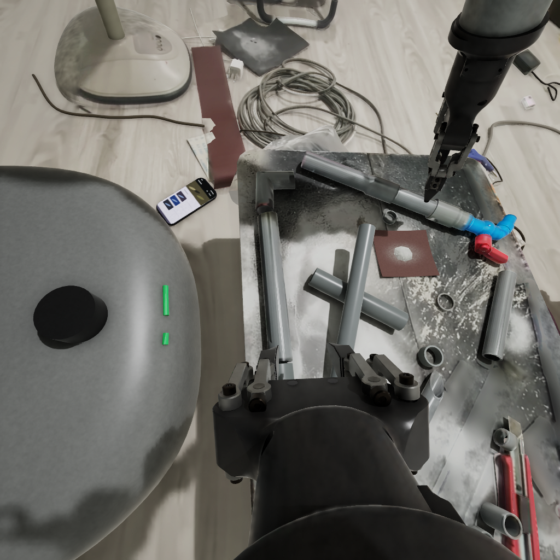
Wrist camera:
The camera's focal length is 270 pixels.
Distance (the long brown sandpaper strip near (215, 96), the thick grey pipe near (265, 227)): 72cm
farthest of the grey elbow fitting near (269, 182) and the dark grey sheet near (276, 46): the dark grey sheet
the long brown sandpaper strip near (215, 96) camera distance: 85cm
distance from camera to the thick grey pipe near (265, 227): 37cm
